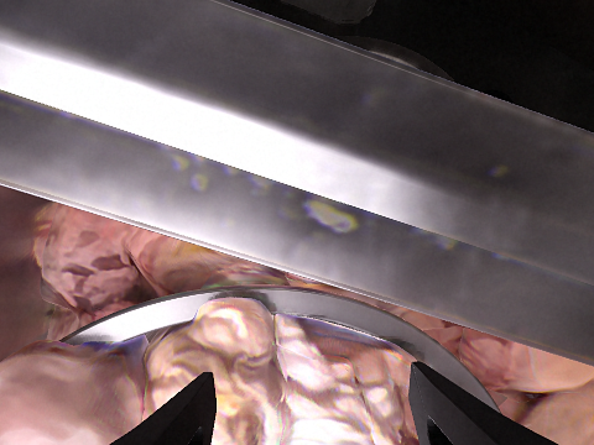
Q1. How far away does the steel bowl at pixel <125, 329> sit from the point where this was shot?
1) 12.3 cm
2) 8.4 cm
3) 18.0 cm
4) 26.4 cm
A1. 3) 18.0 cm

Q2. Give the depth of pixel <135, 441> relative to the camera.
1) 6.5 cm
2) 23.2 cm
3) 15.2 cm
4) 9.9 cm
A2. 1) 6.5 cm

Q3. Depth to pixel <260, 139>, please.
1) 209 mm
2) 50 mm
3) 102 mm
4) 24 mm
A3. 3) 102 mm

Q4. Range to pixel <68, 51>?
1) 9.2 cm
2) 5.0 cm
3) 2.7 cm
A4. 1) 9.2 cm

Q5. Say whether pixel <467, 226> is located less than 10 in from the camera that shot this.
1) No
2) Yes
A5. 2) Yes

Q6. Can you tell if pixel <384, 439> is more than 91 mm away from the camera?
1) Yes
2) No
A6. 1) Yes

